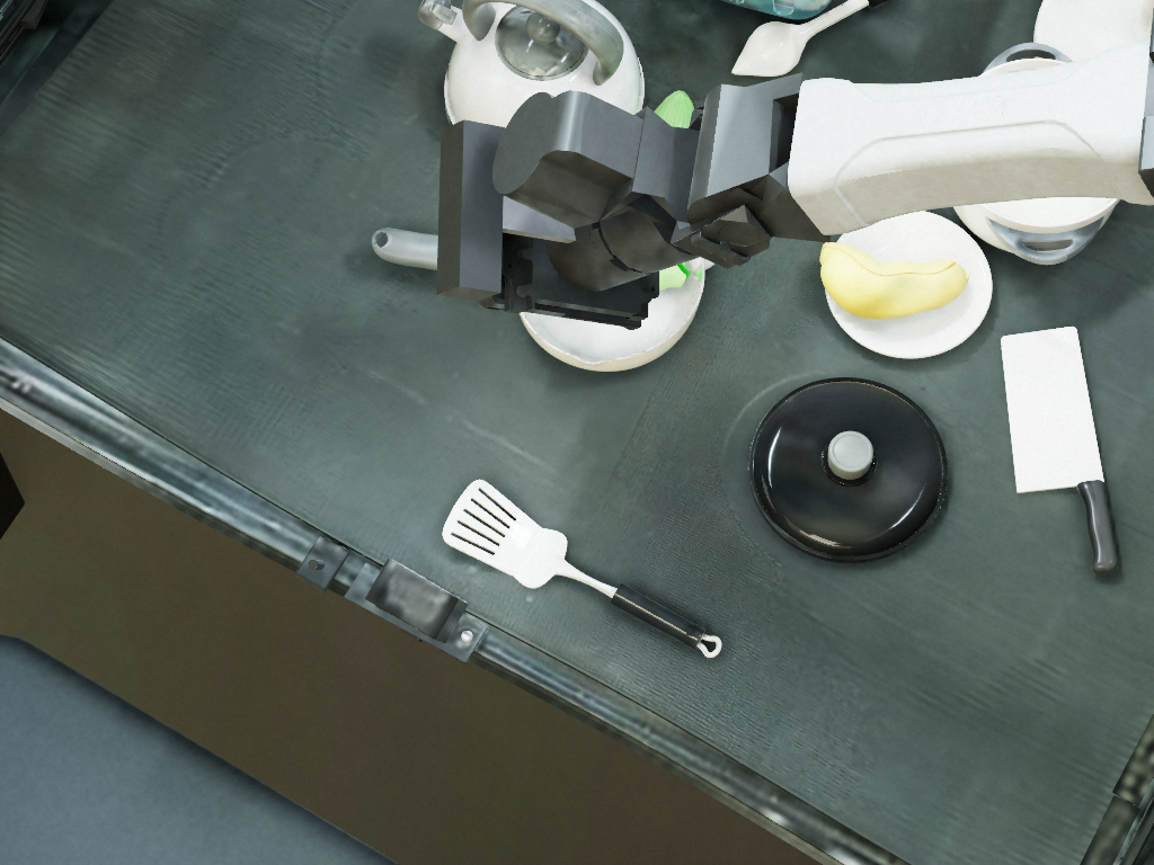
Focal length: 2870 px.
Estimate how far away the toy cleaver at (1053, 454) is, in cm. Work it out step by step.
Actual size ~ 5.0 cm
Edges: (1014, 462), (1097, 447)
Size in pixels = sqrt((1097 - 1014)**2 + (462 - 447)**2) = 84 px
Depth = focal length * actual size / size in pixels = 2870 * 5.0 / 84 = 170.8 cm
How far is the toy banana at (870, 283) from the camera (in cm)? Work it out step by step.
Actual size ~ 8.4 cm
Edges: (821, 276), (958, 296)
Size in pixels = sqrt((958 - 821)**2 + (296 - 276)**2) = 138 px
Depth = focal length * actual size / size in pixels = 2870 * 8.4 / 138 = 174.7 cm
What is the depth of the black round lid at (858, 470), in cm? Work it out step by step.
Actual size ~ 11.8 cm
Edges: (748, 470), (947, 470)
Size in pixels = 947 - 748 = 199 px
Depth = focal length * actual size / size in pixels = 2870 * 11.8 / 199 = 170.2 cm
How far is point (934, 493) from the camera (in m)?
1.689
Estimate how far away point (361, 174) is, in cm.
178.8
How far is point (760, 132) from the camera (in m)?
1.427
